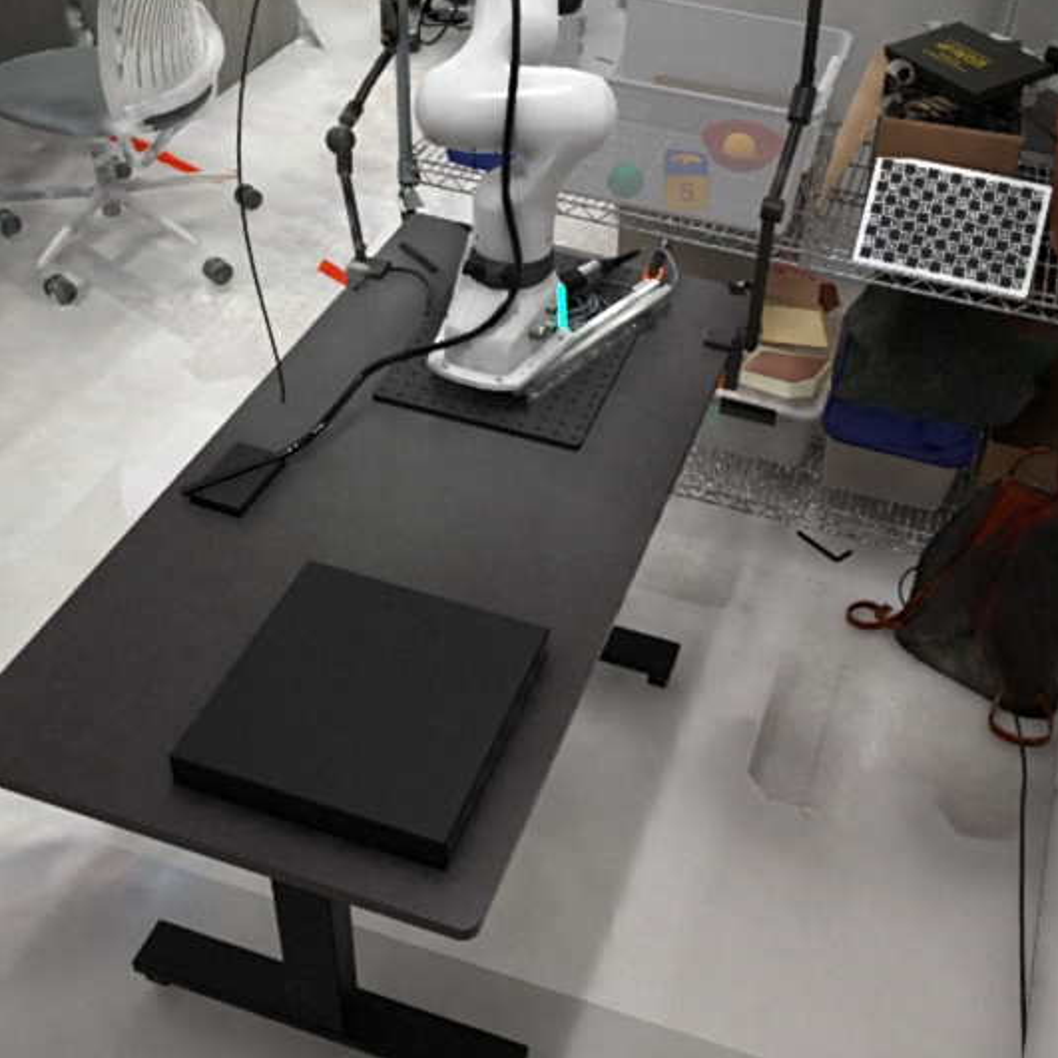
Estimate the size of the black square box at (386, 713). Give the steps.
Physical span ≈ 30.7 cm
Edge pixels: (233, 664), (504, 752)
Span in the image = √((504 − 233)² + (752 − 664)²) = 285 px
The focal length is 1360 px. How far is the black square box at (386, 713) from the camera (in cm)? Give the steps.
Distance = focal length × physical span / span in the image = 1360 × 30.7 / 285 = 146.5 cm
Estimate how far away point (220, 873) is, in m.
2.144
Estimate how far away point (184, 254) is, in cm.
352.4
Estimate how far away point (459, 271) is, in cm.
206.7
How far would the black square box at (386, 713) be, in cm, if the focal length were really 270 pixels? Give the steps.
Distance = focal length × physical span / span in the image = 270 × 30.7 / 285 = 29.1 cm
